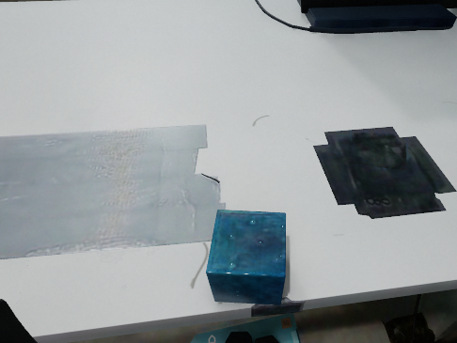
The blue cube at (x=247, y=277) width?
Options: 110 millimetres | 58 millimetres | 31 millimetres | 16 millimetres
58 millimetres
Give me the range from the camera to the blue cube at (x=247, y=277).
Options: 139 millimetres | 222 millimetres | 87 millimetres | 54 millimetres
222 millimetres
